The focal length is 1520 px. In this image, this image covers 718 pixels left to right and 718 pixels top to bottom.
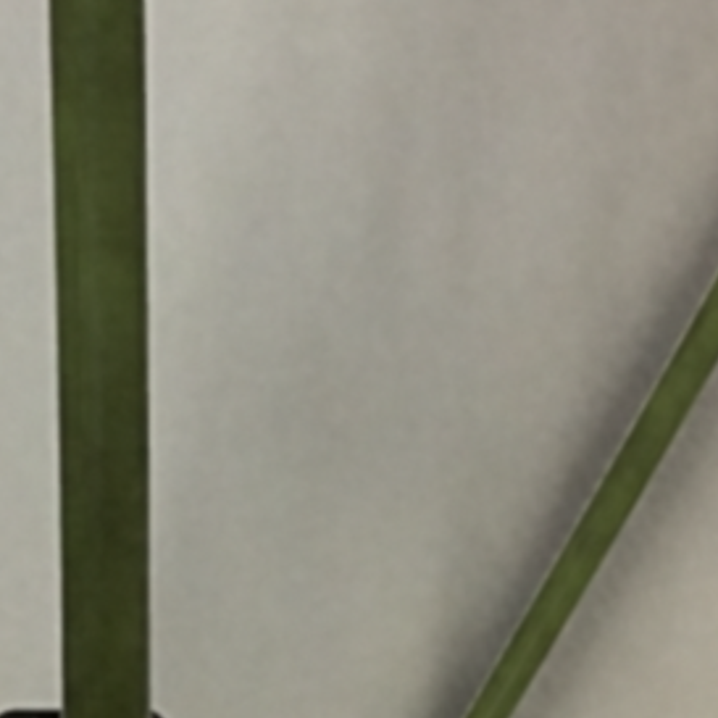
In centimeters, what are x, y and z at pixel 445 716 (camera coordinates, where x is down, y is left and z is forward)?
(4.5, -1.1, 19.4)

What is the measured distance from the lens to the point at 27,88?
214mm

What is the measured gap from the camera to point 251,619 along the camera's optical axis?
19.8 cm

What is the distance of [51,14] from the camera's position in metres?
0.085

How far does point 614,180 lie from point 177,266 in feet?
0.193

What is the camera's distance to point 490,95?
208 millimetres

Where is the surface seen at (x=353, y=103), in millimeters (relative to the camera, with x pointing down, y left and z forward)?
(-35, 1, 209)

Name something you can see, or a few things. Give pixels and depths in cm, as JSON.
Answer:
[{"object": "flower stem", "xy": [88, 27], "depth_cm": 8.3}]

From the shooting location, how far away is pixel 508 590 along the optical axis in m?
0.196

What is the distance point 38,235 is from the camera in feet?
0.688

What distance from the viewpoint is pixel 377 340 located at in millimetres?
203

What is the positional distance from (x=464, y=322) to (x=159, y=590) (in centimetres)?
5.4

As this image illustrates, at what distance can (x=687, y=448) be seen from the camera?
0.198m

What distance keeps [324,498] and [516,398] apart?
0.092 feet
